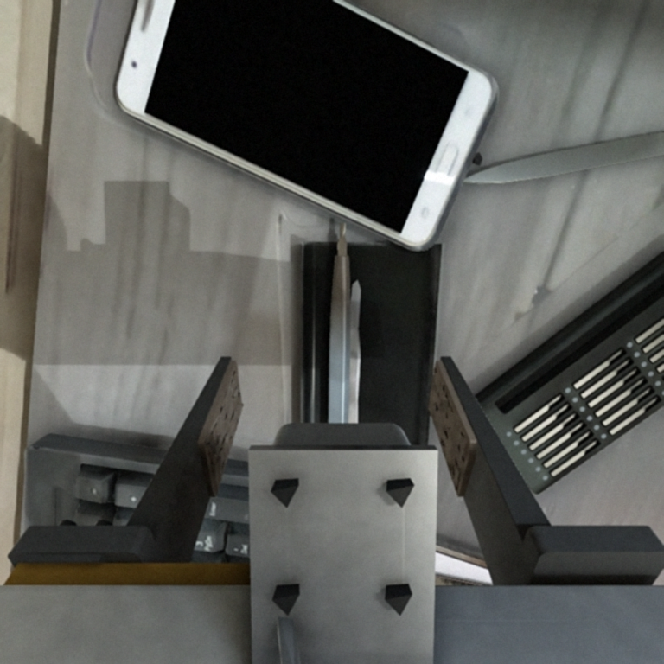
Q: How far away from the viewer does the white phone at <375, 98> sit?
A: ~168 mm
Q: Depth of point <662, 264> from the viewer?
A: ~183 mm
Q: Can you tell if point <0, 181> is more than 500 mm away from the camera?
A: No
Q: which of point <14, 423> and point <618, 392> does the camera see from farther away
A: Point <14, 423>
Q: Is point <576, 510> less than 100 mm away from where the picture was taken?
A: No
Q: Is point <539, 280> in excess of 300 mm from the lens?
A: No
